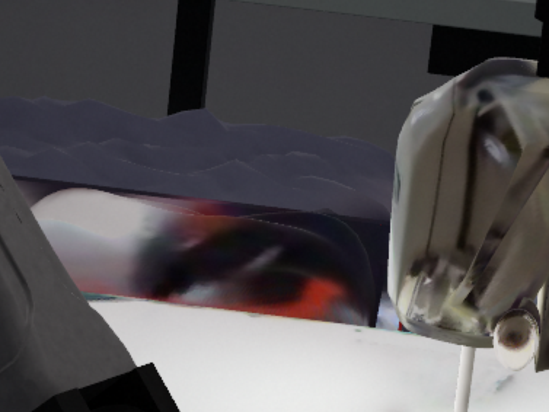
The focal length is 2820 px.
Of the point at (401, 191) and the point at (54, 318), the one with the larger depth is the point at (401, 191).
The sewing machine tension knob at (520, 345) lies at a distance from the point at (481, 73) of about fourteen centimetres.
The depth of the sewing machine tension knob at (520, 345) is one hundred thirty-five centimetres.
